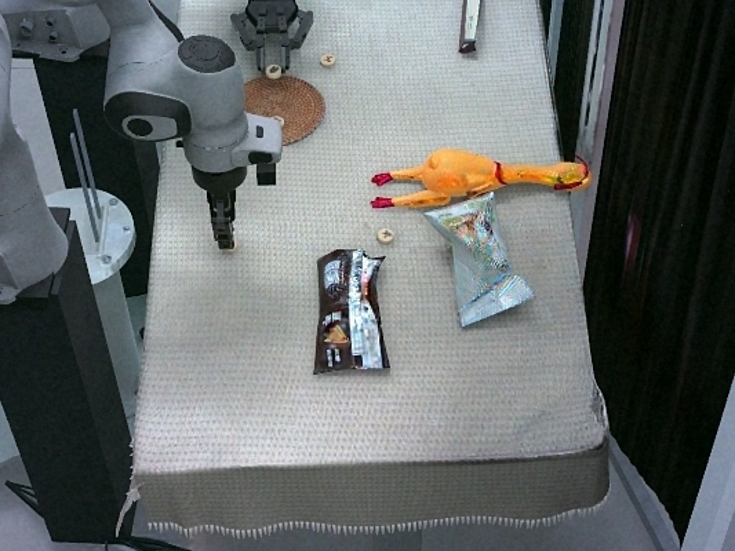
<question>In this photo, does the point at (x=69, y=299) lie less than 10 feet from the point the shot was taken from? Write 1 for yes and 0 for no.</question>
<answer>1</answer>
<question>In this photo, does the dark brown snack bag located at (x=346, y=288) lie less than 16 feet from the point the shot was taken from? Write 1 for yes and 0 for no.</question>
<answer>1</answer>
<question>In this photo, does the point at (x=3, y=161) lie less than 10 feet from the point the shot was taken from? Write 1 for yes and 0 for no.</question>
<answer>1</answer>
<question>In this photo, does the rubber chicken located at (x=455, y=164) lie less than 3.1 feet from the point the shot was taken from? Write 1 for yes and 0 for no.</question>
<answer>0</answer>
